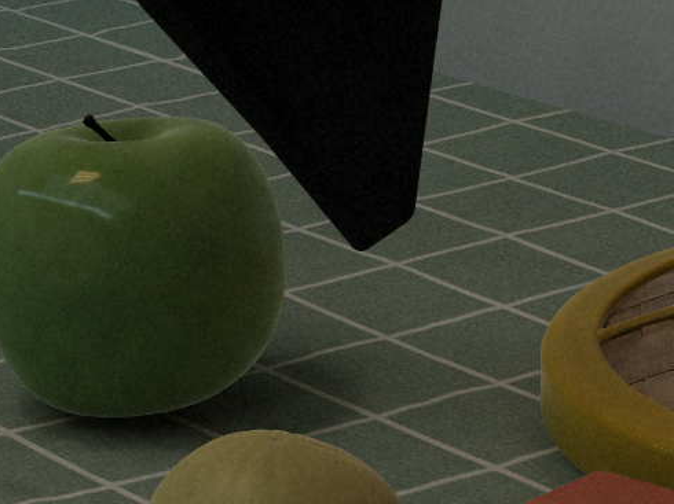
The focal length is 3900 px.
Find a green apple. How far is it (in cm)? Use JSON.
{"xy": [123, 257], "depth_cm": 93.2}
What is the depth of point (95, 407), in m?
0.954
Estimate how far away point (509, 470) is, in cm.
92.5
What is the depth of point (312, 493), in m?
0.825
